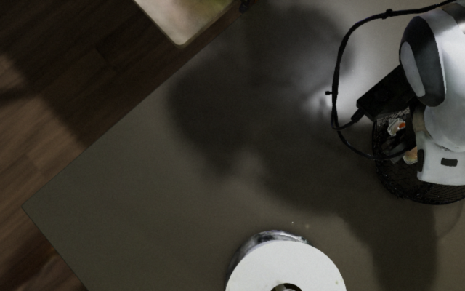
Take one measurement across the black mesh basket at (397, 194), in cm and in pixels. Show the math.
Actual size: about 14.6 cm
Opposite edges: (376, 173), (458, 201)
Apparent size = sqrt((458 - 376)^2 + (201 - 173)^2) = 87 px
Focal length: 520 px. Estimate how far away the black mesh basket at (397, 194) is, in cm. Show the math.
Depth = focal length * actual size / apparent size = 520 * 14.6 / 87 = 87.3 cm
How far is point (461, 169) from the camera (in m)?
0.69
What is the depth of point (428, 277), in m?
0.87
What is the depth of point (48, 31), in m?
2.00
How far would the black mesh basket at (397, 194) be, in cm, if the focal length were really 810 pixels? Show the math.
Depth = focal length * actual size / apparent size = 810 * 14.6 / 87 = 135.9 cm
